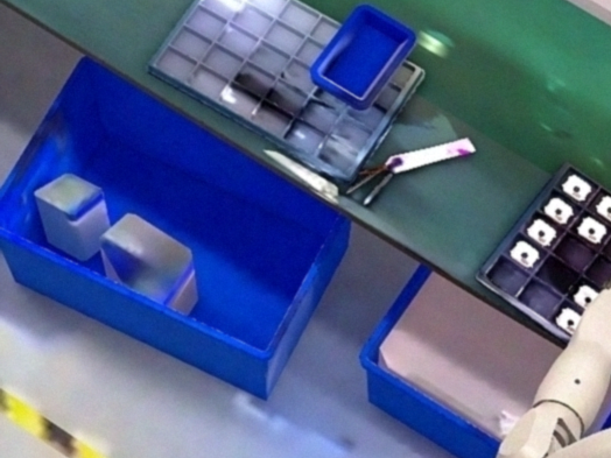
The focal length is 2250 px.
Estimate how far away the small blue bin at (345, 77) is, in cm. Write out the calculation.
Actual span: about 14.2 cm
Edges: (334, 36), (391, 77)
Span in the image = sqrt((391 - 334)^2 + (77 - 36)^2) = 70 px
Distance = focal length * actual span / span in the image = 2250 * 14.2 / 70 = 456.4 cm
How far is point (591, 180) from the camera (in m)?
4.345
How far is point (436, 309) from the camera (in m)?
4.737
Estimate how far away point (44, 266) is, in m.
4.772
